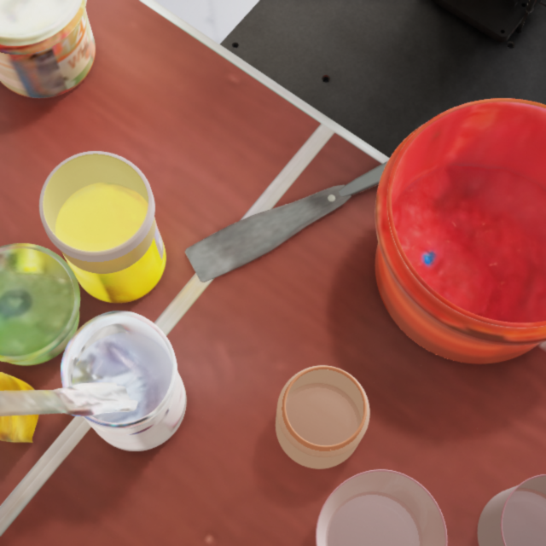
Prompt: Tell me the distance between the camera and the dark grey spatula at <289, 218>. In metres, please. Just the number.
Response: 1.00

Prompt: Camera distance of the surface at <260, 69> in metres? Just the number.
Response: 1.39

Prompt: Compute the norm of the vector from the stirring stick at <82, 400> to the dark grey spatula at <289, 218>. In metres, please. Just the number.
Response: 0.33

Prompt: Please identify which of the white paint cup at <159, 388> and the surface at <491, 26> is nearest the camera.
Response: white paint cup at <159, 388>

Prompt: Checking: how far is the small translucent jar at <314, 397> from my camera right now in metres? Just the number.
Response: 0.94

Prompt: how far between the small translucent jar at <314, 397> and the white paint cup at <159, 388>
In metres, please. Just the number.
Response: 0.17

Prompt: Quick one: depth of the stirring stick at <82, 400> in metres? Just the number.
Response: 0.78

